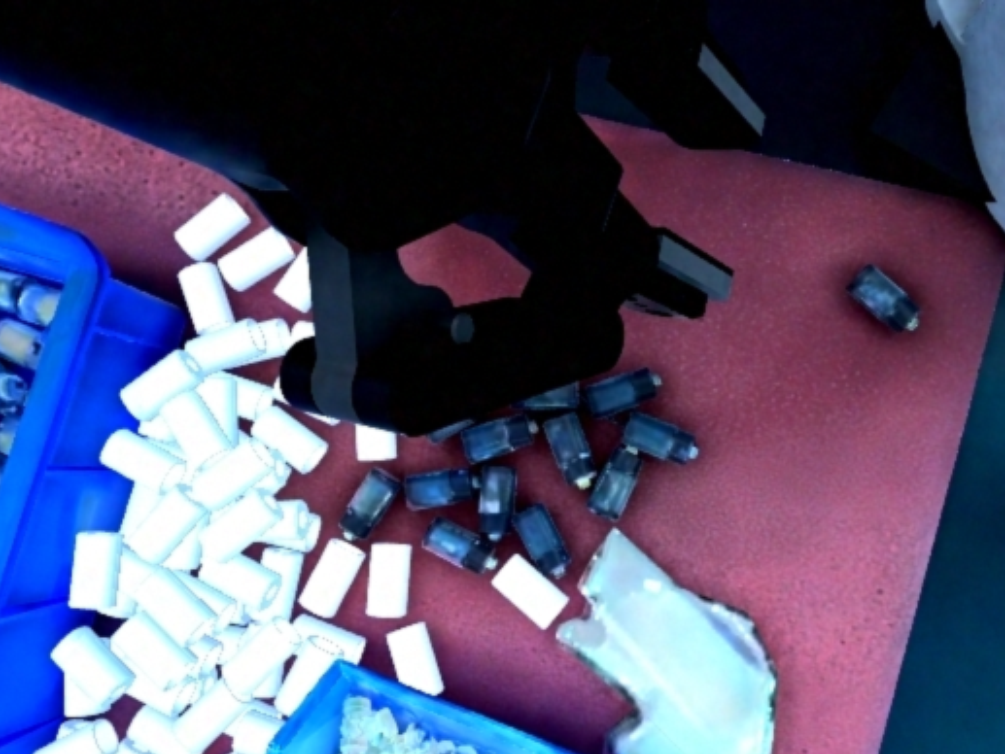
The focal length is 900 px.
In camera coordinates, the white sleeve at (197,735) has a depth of 30 cm.
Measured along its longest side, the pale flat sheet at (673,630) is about 8 cm.
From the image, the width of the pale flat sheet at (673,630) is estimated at 3 cm.
